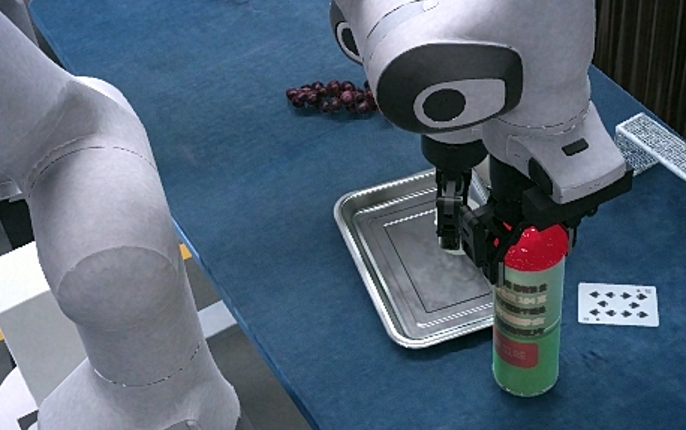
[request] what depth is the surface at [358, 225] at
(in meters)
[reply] approximately 1.40 m
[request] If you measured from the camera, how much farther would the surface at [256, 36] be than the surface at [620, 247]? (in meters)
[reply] approximately 0.34 m
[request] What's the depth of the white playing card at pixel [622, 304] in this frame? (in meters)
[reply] approximately 1.28 m
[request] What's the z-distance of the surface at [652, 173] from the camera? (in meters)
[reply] approximately 1.42 m
